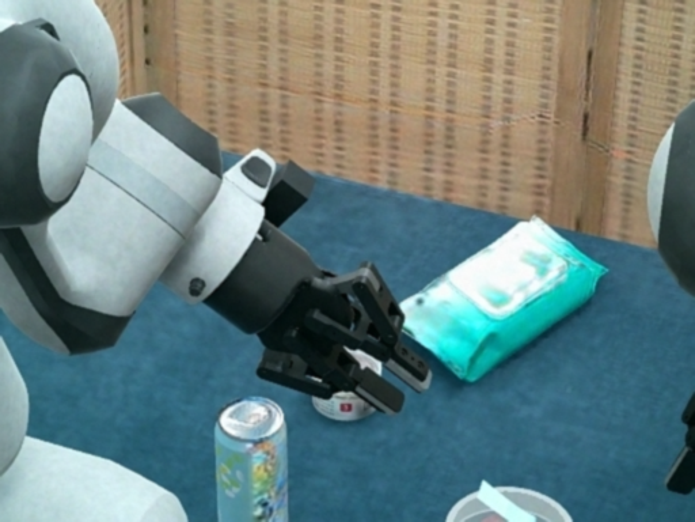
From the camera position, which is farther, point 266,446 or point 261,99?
point 261,99

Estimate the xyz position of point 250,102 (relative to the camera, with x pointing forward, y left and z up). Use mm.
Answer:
(2875, 110, 179)

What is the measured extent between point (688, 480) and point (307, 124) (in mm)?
1059

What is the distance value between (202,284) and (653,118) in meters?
1.053

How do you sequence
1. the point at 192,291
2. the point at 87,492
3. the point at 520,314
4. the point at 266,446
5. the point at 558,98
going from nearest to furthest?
the point at 87,492, the point at 192,291, the point at 266,446, the point at 520,314, the point at 558,98

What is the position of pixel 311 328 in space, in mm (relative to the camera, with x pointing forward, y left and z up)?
(1830, 26, -48)

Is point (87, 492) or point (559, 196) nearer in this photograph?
point (87, 492)

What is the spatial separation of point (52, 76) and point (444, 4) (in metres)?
1.473

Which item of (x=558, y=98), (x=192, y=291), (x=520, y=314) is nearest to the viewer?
(x=192, y=291)

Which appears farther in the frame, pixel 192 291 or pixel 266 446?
pixel 266 446

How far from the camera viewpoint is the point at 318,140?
2.880 metres

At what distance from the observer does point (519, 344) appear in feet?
7.325

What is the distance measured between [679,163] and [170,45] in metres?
1.627

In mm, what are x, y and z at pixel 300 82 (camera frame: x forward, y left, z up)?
(2840, 52, 199)

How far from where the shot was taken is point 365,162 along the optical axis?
113.42 inches

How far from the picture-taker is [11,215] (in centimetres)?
130.2

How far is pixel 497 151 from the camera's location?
2826 millimetres

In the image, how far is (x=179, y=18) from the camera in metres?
2.833

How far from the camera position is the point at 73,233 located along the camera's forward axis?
167.1 centimetres

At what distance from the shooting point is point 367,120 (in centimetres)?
284.6

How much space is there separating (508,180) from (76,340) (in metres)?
1.225

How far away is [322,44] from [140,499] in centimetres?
135.0

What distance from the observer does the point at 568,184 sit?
2.822 m
